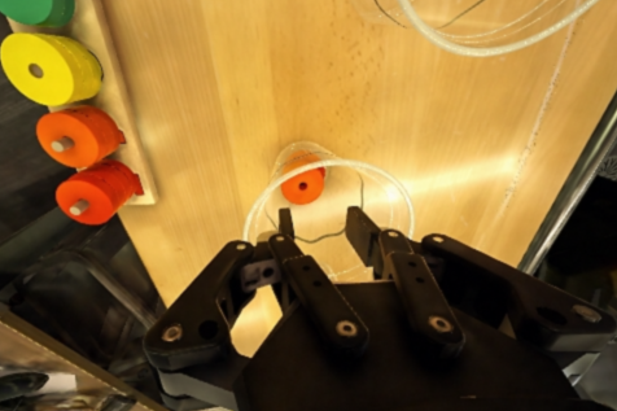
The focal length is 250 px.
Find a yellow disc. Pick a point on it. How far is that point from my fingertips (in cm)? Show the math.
Where the fingertips would meet: at (318, 220), depth ≈ 16.4 cm
Yellow disc: at (14, 48), depth ≈ 13.6 cm
Forward = object depth − fingertip depth = 13.6 − 16.4 = -2.8 cm
Right of the fingertips ≈ -17.1 cm
Down from the fingertips ≈ -9.5 cm
Straight-line distance = √(forward² + right² + down²) = √((-2.8)² + (-17.1)² + (-9.5)²) = 19.8 cm
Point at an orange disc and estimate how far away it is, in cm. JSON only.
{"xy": [77, 126], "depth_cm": 15.8}
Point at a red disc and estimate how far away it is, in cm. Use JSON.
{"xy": [100, 197], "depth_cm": 17.4}
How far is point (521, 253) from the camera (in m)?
0.300
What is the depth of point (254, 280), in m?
0.113
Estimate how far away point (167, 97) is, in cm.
19.1
